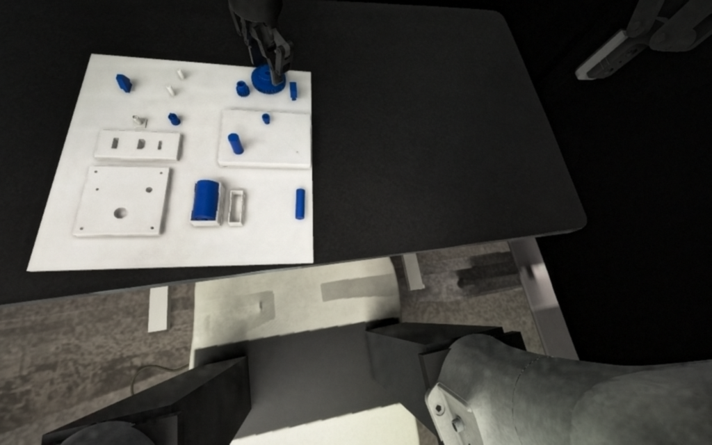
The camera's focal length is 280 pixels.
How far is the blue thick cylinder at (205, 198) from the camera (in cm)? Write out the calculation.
True span ≈ 6.1 cm
Opposite edges: (203, 220), (208, 180)
Span in pixels = √((208 − 203)² + (220 − 180)²) = 40 px
Distance = focal length × true span ÷ span in pixels = 280 × 6.1 ÷ 40 = 42.7 cm
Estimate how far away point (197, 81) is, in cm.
51.8
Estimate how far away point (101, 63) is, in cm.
49.9
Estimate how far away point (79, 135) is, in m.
0.45
